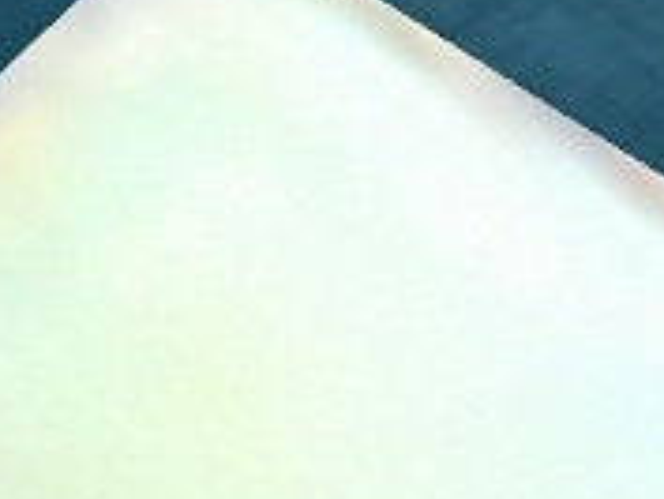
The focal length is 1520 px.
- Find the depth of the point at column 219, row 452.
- That's 173mm.
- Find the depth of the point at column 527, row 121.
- That's 185mm.
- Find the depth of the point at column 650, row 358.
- That's 168mm.
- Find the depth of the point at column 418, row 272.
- That's 179mm.
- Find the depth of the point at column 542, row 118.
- That's 185mm.
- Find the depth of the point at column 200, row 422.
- That's 175mm.
